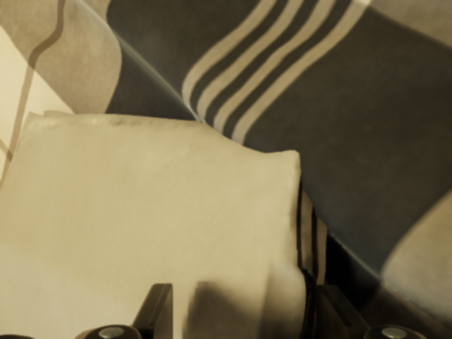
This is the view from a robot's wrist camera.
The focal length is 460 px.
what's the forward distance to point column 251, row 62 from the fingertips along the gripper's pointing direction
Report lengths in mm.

Estimated 33 mm.

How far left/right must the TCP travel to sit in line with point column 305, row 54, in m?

Roughly 0.021 m right.

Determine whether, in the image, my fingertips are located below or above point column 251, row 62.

In the image, the fingertips are below point column 251, row 62.

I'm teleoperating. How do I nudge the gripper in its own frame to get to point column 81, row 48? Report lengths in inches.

Shift 3.6 in left, 4.3 in up and 5.4 in forward.

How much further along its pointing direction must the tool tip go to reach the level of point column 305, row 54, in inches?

0.8 in from the fingertips.

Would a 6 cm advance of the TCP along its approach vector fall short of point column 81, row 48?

Yes

